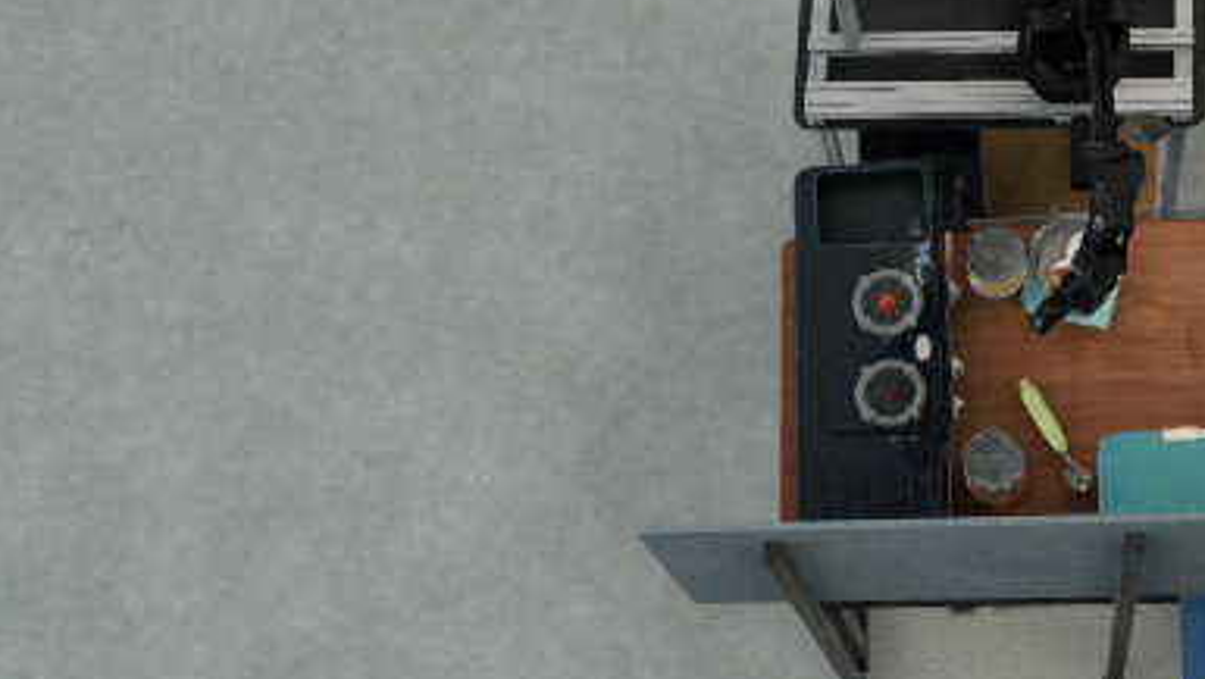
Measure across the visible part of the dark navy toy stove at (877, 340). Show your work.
Actual size: about 17.5 cm
Edge pixels: (795, 341), (947, 340)
Apparent size = sqrt((947 - 795)^2 + (341 - 340)^2) = 152 px
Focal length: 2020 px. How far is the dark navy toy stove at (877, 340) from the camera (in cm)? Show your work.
Depth = focal length * actual size / apparent size = 2020 * 17.5 / 152 = 232.6 cm
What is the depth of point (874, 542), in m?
2.114
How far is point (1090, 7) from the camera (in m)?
2.029
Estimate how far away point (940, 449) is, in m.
2.275
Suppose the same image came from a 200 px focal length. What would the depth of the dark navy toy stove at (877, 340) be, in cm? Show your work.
Depth = focal length * actual size / apparent size = 200 * 17.5 / 152 = 23.0 cm
